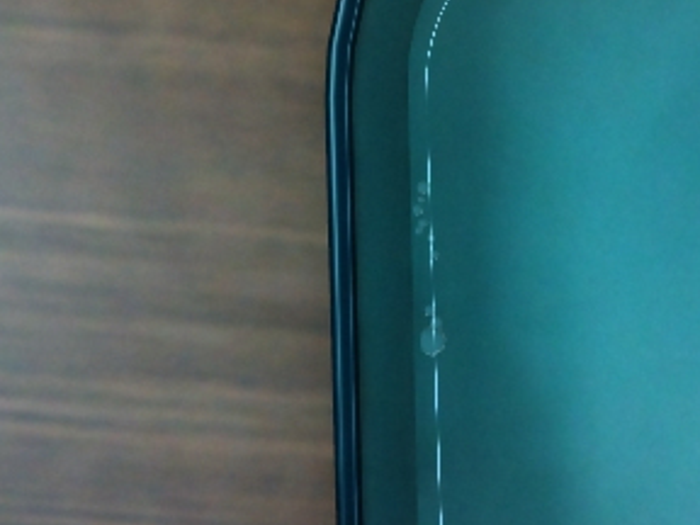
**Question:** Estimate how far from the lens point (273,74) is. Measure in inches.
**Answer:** 6.1 inches

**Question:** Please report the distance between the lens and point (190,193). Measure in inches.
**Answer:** 6.1 inches

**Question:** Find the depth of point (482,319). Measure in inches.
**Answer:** 5.8 inches

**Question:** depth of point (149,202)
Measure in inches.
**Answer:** 6.1 inches

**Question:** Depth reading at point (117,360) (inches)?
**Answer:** 6.2 inches

